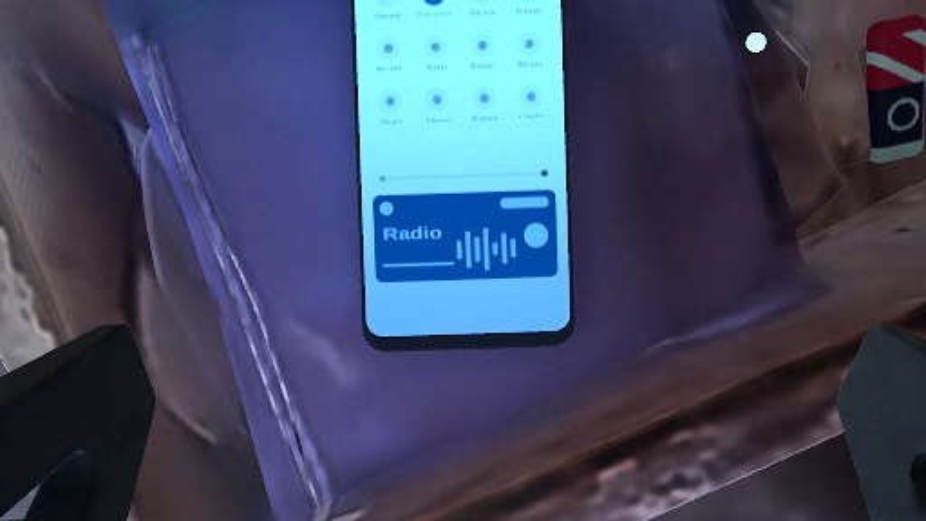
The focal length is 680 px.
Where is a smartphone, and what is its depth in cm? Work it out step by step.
Location: (503, 198)
Edge pixels: (356, 176), (569, 170)
Apparent size = √((569 - 356)² + (176 - 170)²) = 213 px
Physical size ≈ 7.1 cm
Distance = focal length × physical size / apparent size = 680 × 7.1 / 213 = 22.7 cm
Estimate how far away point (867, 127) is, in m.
0.295
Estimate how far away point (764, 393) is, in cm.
17.2
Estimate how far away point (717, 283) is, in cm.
24.9
